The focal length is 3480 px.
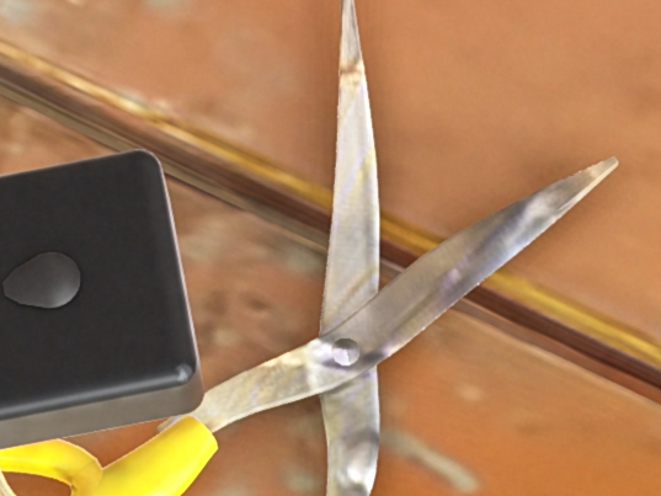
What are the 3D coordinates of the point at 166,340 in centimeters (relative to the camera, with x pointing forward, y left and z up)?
(56.3, 2.7, -1.5)

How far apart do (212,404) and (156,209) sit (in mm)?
147

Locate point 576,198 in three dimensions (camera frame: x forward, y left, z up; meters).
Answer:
(0.745, -0.053, 0.011)

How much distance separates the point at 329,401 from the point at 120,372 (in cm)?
16.2

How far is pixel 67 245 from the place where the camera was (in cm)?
56.9

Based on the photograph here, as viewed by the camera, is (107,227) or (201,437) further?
(201,437)

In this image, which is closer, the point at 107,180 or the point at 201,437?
the point at 107,180

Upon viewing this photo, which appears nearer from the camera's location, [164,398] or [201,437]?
[164,398]

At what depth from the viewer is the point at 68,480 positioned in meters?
0.704

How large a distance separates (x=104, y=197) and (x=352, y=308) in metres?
0.163

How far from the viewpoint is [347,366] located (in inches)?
28.35

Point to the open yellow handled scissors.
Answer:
(185,448)

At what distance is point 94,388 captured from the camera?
0.562m

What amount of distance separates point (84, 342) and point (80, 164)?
3.1cm

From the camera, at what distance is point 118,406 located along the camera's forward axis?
56.8 centimetres

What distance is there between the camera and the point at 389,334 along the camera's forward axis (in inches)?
28.52

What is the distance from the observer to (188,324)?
566 mm

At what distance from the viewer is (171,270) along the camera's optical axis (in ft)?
1.863
